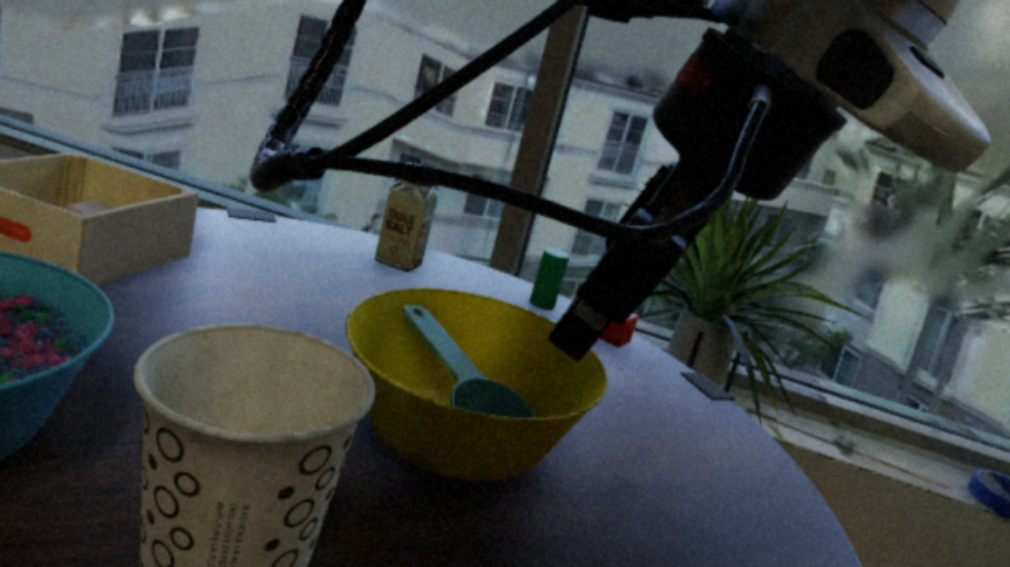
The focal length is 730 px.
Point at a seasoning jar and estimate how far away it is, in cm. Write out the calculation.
Pixel: (397, 242)
Endpoints: (396, 268), (416, 184)
Size in the image = √((416 - 396)² + (268 - 184)²) = 86 px
Physical size ≈ 9.3 cm
Distance from the camera = focal length × physical size / size in the image = 730 × 9.3 / 86 = 78.9 cm
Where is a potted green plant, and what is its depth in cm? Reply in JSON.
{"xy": [725, 252], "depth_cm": 109.7}
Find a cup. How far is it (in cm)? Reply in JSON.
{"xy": [236, 387], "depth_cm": 32.2}
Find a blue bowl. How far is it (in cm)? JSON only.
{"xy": [2, 426], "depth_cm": 33.1}
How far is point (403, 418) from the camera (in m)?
0.418
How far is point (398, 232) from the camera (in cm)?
76.3
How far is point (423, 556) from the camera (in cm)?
37.6
